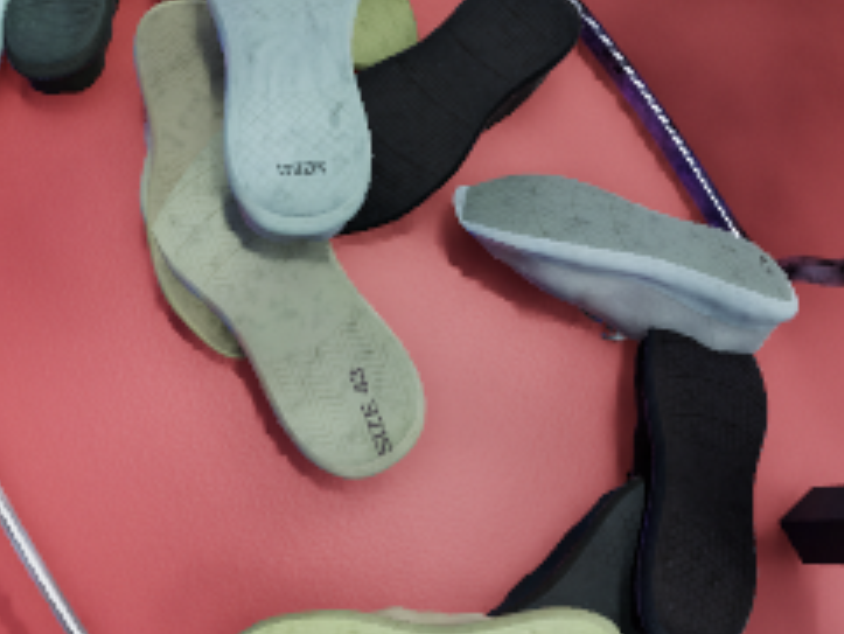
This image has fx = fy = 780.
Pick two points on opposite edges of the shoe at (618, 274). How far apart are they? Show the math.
Actual size ≈ 8.9 cm
Edge pixels: (601, 325), (641, 207)
Size in pixels = sqrt((641 - 601)^2 + (325 - 207)^2) = 125 px
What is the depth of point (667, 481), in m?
0.462
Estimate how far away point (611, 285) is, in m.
0.501
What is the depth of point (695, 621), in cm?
42.4
